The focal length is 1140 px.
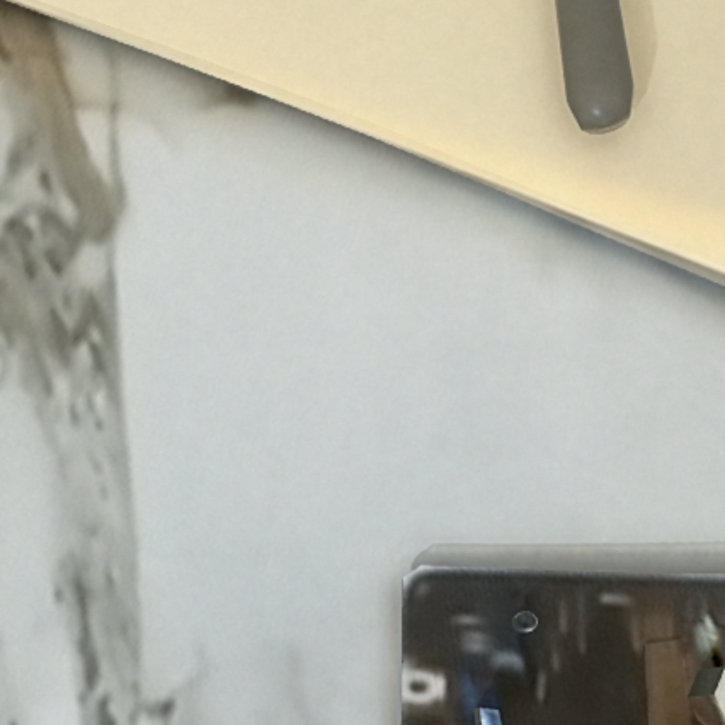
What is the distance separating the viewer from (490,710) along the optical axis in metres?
0.275

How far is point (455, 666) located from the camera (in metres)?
0.287

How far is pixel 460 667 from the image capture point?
0.287 m

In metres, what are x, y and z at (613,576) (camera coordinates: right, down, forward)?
(0.065, 0.056, 0.297)

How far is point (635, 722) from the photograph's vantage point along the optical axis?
0.284 m

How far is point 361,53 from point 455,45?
28 mm

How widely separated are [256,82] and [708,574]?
18.8 centimetres

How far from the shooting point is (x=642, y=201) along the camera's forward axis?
0.333m

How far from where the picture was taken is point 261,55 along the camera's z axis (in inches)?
13.54

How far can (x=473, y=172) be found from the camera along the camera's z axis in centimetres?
33.8

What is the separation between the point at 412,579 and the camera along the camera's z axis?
295mm

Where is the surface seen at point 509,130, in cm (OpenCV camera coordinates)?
(4.2, -6.6, 33.9)

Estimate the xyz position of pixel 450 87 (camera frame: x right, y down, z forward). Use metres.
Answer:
(0.025, -0.079, 0.343)

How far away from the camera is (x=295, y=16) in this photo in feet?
1.146
